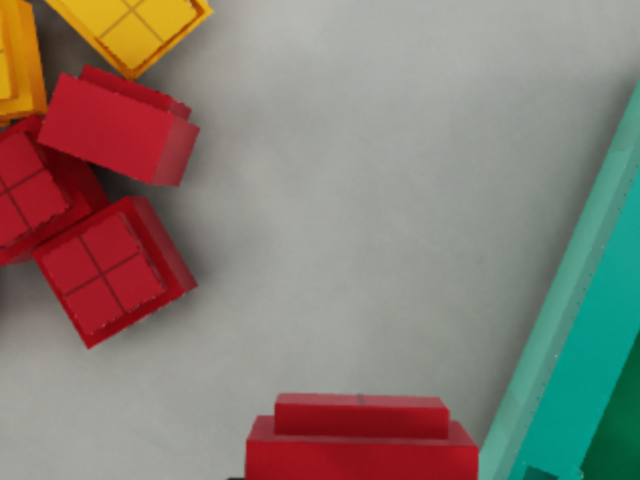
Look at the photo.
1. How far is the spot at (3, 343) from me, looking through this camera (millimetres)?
Around 229 millimetres.
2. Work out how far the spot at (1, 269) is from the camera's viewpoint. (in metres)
Around 0.228 metres.
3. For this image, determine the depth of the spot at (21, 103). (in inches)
Around 8.0 inches.
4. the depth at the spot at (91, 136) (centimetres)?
Around 19.1 centimetres.
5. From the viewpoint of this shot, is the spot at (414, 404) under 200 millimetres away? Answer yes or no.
Yes.
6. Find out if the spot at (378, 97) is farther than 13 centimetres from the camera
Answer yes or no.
Yes.
